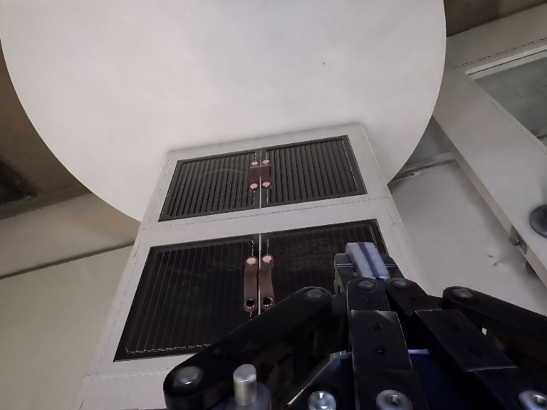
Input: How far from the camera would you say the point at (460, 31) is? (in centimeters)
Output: Maybe 136.9 cm.
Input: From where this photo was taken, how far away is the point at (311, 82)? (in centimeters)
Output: 75.4 cm.
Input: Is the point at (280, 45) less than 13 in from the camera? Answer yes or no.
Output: No
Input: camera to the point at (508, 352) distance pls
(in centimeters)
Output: Approximately 9.8 cm.
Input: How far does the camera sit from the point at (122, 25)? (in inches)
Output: Its depth is about 26.5 in.
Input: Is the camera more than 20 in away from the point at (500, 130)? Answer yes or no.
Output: Yes
